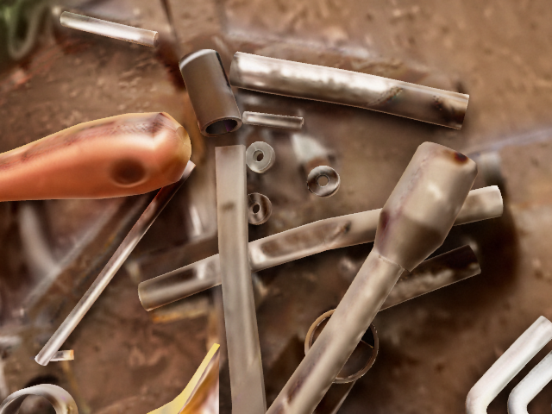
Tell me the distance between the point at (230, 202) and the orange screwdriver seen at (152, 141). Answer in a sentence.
A string stretched from the point at (230, 202) to the orange screwdriver seen at (152, 141) would measure 1.4 inches.

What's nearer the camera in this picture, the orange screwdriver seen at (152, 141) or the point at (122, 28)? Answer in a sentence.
In the depth comparison of the orange screwdriver seen at (152, 141) and the point at (122, 28), the closer one is the orange screwdriver seen at (152, 141).

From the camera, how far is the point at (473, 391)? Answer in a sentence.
The point at (473, 391) lies at roughly 7.6 inches from the camera.

